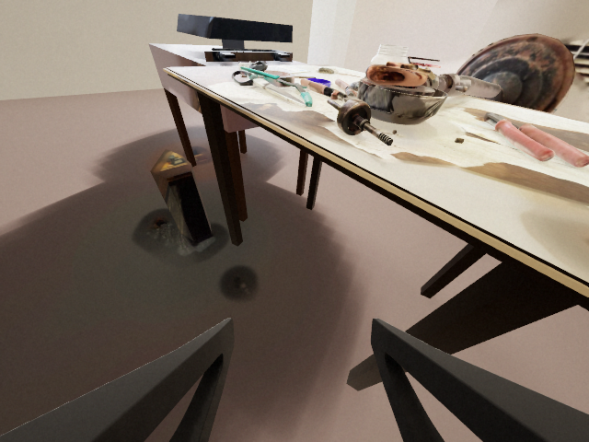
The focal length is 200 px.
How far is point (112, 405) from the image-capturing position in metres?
0.04

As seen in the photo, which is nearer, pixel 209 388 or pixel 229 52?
pixel 209 388

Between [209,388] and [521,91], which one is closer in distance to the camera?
[209,388]

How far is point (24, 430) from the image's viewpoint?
0.03 meters

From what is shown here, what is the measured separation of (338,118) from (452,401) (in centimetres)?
32.0

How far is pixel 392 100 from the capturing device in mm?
314

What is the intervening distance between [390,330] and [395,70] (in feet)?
1.26

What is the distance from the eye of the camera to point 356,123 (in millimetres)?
287

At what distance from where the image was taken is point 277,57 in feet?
3.16

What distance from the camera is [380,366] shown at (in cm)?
8.6

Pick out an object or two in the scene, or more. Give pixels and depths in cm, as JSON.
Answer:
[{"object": "rotor shaft", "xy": [357, 110], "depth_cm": 28.8}, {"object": "red handled pliers", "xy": [529, 133], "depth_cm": 35.6}, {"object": "scissors", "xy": [278, 90], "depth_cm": 44.3}, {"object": "dark appliance", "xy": [236, 38], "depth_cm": 85.2}, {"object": "teal handled wire cutter", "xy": [307, 101], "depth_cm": 40.7}]

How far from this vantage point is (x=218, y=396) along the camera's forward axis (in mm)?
78

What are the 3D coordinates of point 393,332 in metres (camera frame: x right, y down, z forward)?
(0.038, 0.043, 0.076)

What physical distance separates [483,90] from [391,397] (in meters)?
0.96

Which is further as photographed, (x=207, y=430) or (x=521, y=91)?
(x=521, y=91)

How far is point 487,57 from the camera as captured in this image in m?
0.85

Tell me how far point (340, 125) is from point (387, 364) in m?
0.30

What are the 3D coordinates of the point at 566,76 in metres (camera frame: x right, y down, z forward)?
(1.011, -0.536, 0.737)
